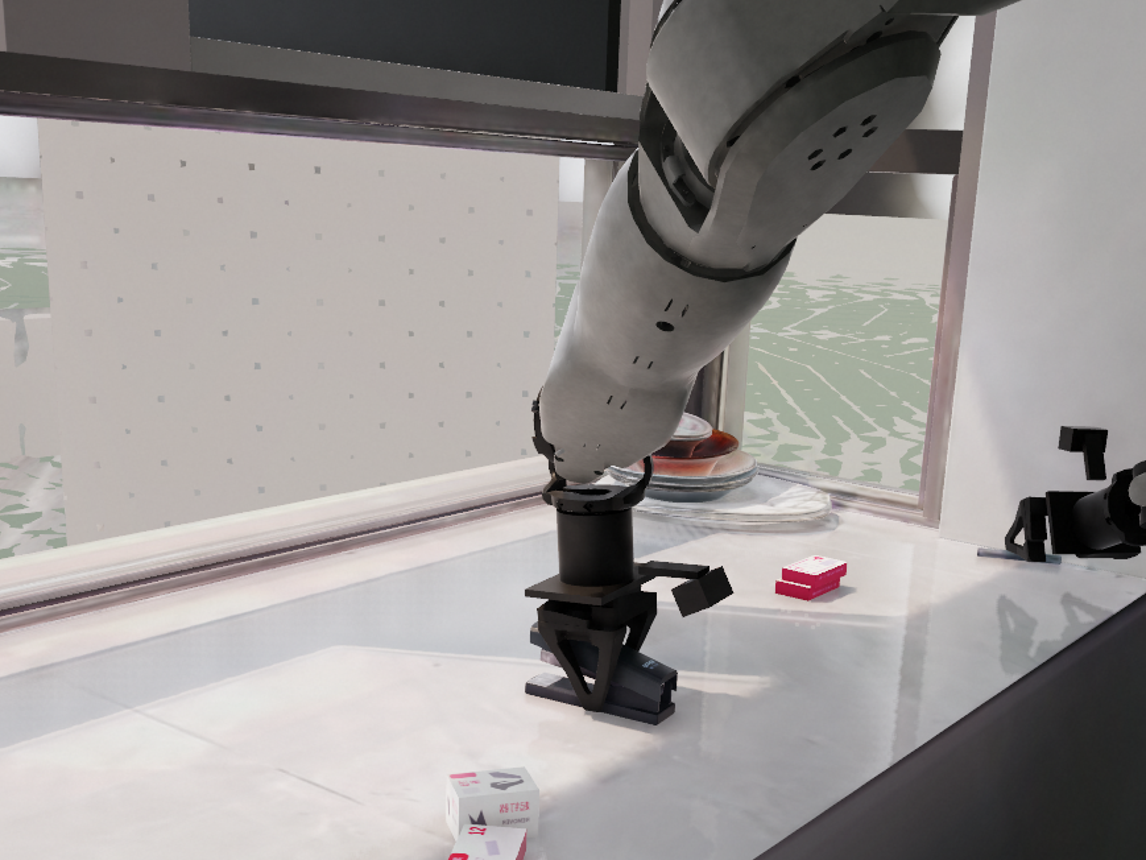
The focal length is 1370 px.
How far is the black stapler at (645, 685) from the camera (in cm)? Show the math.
True size ~ 4.8 cm
Endpoints: (634, 719), (654, 659)
Size in the image = sqrt((654 - 634)**2 + (719 - 659)**2) = 63 px
Distance = focal length * true size / size in the image = 1370 * 4.8 / 63 = 104.4 cm
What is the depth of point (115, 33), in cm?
112.8
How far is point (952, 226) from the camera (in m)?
1.603
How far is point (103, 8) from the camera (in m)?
1.116
